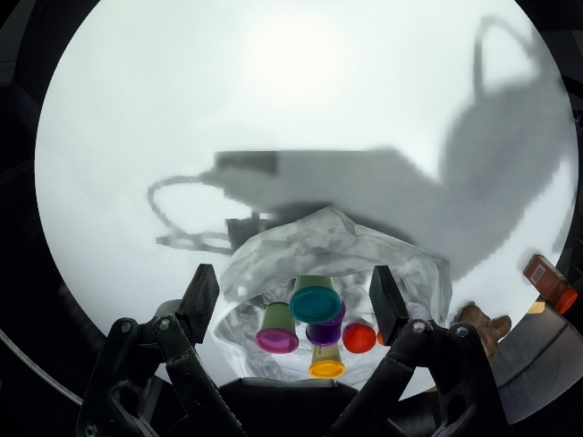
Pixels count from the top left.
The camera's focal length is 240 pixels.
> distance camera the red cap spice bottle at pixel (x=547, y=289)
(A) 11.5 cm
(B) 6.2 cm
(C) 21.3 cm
C
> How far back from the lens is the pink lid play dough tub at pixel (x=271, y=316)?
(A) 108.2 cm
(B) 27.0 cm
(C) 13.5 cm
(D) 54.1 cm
B
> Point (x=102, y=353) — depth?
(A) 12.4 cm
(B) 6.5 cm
B
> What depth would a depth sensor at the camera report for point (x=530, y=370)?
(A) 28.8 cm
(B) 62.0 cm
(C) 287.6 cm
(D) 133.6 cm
B
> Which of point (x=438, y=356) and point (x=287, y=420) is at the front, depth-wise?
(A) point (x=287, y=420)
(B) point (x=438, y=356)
A
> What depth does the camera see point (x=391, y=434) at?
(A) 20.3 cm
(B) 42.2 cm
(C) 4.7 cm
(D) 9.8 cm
C
